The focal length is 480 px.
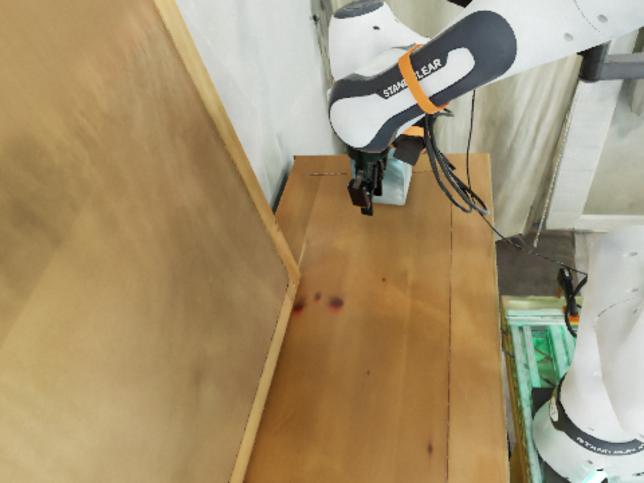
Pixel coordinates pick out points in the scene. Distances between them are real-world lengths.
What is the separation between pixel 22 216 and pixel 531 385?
79.5 centimetres

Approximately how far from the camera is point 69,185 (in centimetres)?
44.5

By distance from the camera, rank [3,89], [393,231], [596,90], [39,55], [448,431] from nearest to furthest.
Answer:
1. [3,89]
2. [39,55]
3. [448,431]
4. [393,231]
5. [596,90]

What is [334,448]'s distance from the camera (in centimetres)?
73.7

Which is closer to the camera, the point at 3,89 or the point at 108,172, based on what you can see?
the point at 3,89

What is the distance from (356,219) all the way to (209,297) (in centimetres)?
48.1

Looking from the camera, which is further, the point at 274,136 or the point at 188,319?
the point at 274,136

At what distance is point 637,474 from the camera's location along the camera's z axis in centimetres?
67.5

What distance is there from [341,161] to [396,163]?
0.252 meters

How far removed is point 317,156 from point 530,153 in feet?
2.688

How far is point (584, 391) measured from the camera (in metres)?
0.582

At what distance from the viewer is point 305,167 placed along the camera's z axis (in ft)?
4.006

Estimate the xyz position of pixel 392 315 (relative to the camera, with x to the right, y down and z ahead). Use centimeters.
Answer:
(13.0, 13.7, 87.9)

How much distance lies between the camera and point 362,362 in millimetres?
826

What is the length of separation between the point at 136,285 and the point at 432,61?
382 millimetres

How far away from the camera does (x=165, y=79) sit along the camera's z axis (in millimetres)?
582

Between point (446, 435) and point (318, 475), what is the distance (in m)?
0.200

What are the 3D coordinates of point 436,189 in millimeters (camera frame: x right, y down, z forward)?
(262, -118, 1084)

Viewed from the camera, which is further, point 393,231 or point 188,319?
point 393,231

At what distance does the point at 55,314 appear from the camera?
42.7 cm

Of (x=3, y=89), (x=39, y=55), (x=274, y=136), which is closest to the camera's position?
(x=3, y=89)

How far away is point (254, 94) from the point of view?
1.047 metres

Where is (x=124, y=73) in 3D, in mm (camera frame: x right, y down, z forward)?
(-208, -177, 516)
